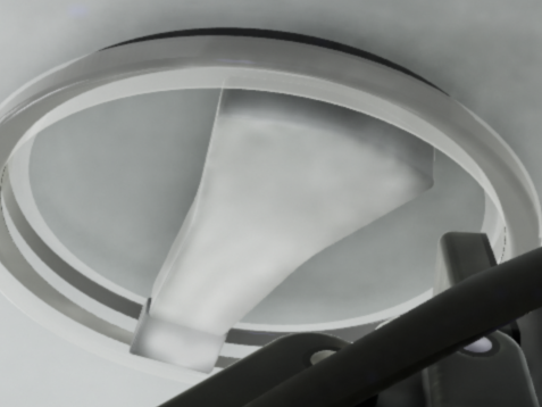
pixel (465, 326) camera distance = 8.1 centimeters.
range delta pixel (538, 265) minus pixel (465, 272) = -6.7 centimeters.
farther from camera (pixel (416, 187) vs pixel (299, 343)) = Pixel (416, 187).
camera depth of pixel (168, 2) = 15.2 centimeters.
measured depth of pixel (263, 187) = 14.9 centimeters.
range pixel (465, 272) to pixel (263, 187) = 3.2 centimeters.
